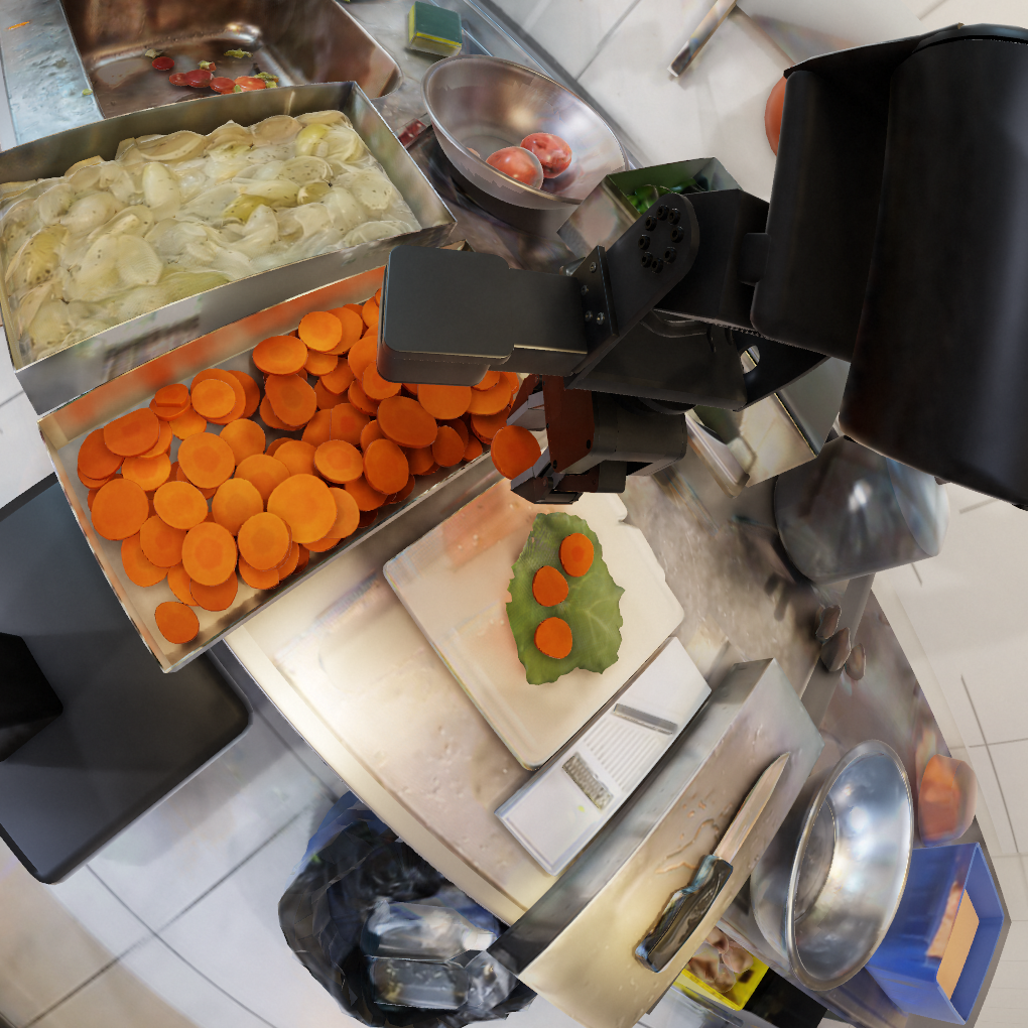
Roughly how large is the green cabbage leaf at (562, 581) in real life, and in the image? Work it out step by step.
True size ≈ 12.4 cm
Edge pixels: (549, 513), (578, 666)
Apparent size = sqrt((578 - 549)^2 + (666 - 513)^2) = 156 px
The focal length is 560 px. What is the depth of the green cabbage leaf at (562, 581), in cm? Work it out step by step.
Distance from the camera = focal length * true size / apparent size = 560 * 12.4 / 156 = 44.5 cm
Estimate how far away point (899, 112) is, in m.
0.105
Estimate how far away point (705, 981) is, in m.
0.789
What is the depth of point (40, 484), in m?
0.673
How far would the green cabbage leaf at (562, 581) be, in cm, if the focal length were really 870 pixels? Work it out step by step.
Distance from the camera = focal length * true size / apparent size = 870 * 12.4 / 156 = 69.2 cm
